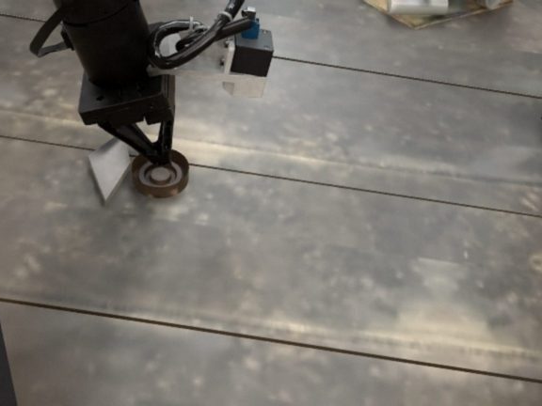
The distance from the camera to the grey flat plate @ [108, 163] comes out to 75.1 cm.
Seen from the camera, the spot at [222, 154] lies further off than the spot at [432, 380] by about 16.2 cm.
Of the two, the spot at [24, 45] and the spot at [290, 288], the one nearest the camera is the spot at [290, 288].
